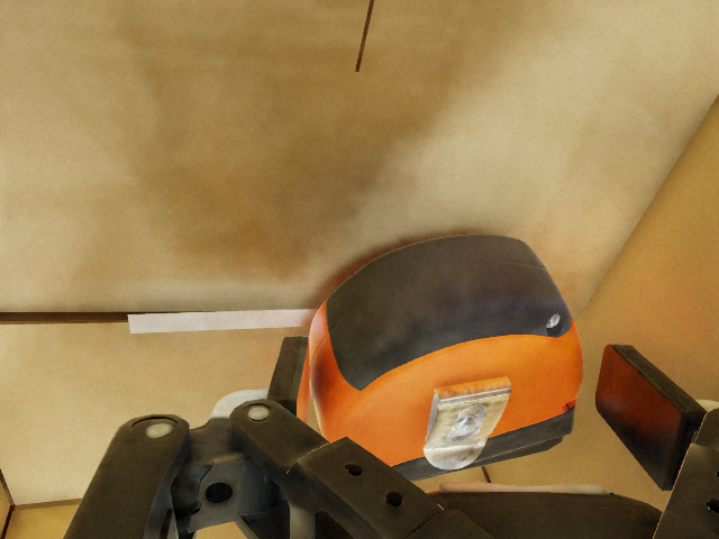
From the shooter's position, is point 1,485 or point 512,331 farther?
point 1,485

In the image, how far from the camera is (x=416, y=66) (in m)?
0.130

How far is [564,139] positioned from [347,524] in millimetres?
118

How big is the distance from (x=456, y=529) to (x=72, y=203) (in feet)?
0.385

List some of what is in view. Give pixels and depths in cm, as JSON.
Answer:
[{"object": "orange measuring tape", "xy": [494, 330], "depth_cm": 13.1}]

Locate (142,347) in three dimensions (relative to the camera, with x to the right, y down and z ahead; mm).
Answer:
(-67, 24, 167)

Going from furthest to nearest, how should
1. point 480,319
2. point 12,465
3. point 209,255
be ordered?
1. point 12,465
2. point 209,255
3. point 480,319

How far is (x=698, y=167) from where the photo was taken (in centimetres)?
15.5

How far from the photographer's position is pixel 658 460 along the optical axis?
0.419 ft

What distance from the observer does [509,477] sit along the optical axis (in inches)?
9.41

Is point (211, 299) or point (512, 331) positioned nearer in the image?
point (512, 331)

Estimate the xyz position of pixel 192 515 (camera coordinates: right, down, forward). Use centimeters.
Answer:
(-3.2, 4.7, 10.3)

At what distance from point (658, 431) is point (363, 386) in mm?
71

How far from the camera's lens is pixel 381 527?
76mm

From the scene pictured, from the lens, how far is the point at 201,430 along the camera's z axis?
11.1 cm

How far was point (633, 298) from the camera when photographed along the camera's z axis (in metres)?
0.176

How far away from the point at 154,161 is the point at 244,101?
27mm

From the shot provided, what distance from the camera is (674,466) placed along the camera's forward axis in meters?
0.124
